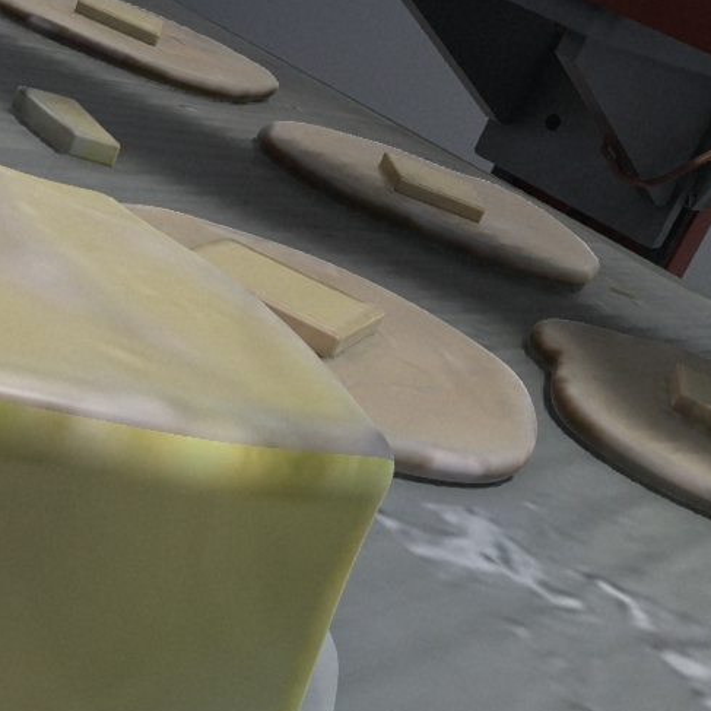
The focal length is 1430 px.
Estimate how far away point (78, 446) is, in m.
0.114
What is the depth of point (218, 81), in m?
0.461
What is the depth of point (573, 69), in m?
0.711
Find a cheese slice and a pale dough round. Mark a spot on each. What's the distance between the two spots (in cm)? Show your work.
Cheese slice: pixel (104, 13), depth ≈ 47.3 cm
Pale dough round: pixel (324, 151), depth ≈ 42.5 cm
Difference in the image plane ≈ 8.6 cm
Depth difference = 47.3 − 42.5 = 4.8 cm
Straight-line distance = √(difference in the image plane² + depth difference²) = √(8.6² + 4.8²) = 9.8 cm
